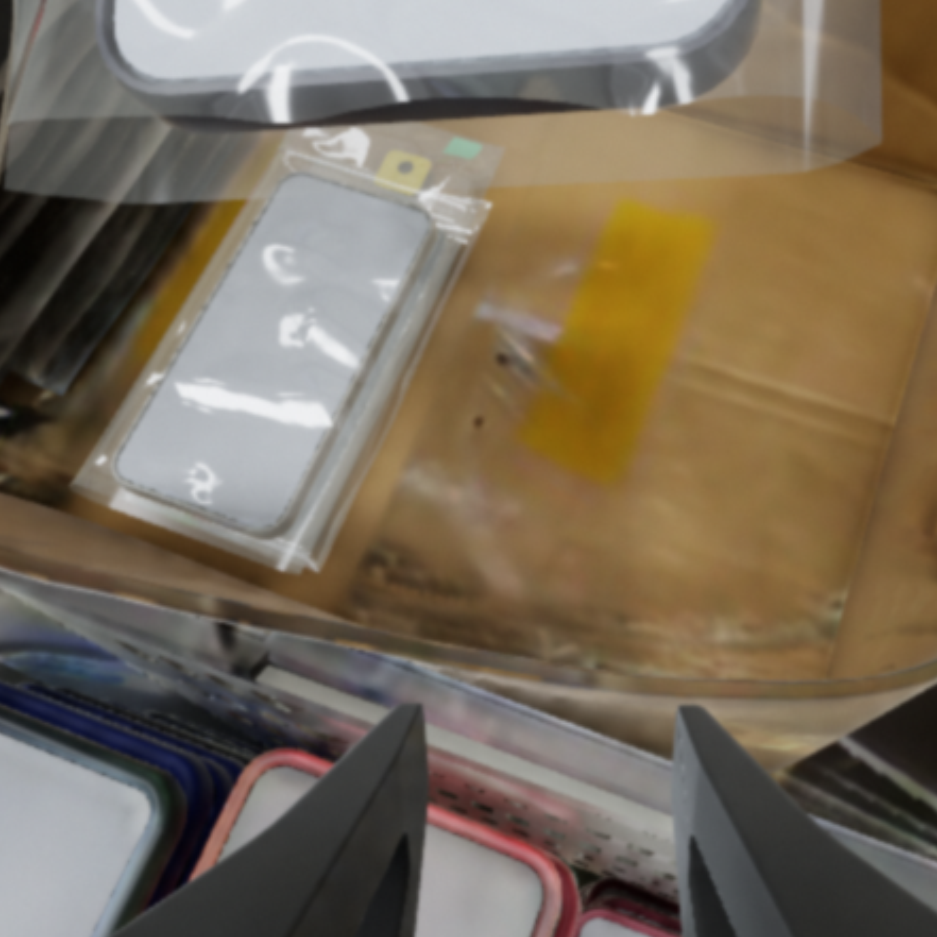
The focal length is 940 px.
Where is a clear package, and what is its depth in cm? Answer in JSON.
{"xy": [281, 287], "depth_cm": 38.4}
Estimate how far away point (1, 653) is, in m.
0.263
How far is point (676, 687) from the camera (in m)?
0.202
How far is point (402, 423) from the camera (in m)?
0.390
